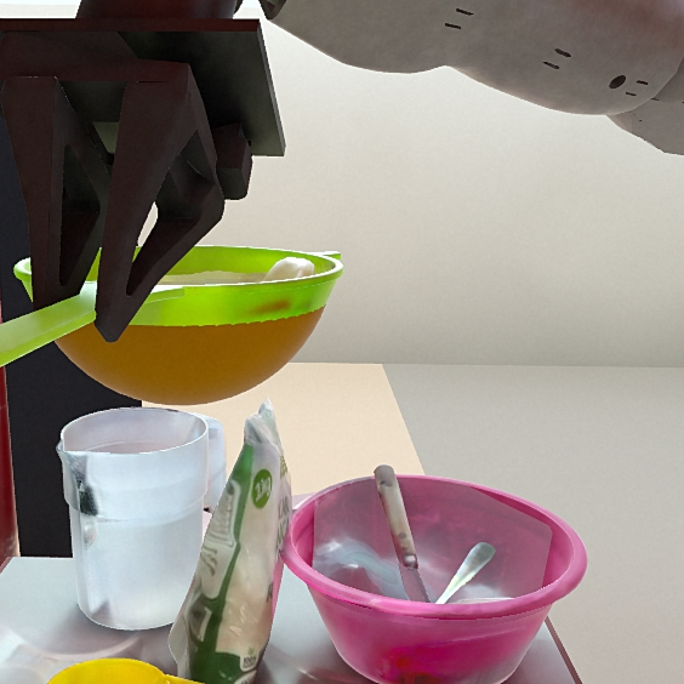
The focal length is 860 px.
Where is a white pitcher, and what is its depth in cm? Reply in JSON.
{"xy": [119, 494], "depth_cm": 68.4}
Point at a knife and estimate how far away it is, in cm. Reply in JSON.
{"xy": [410, 574], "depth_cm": 70.5}
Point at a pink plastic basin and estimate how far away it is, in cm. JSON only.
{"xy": [465, 655], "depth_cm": 61.1}
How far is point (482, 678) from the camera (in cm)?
63.2
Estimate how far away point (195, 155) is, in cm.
30.0
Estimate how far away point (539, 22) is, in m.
0.453
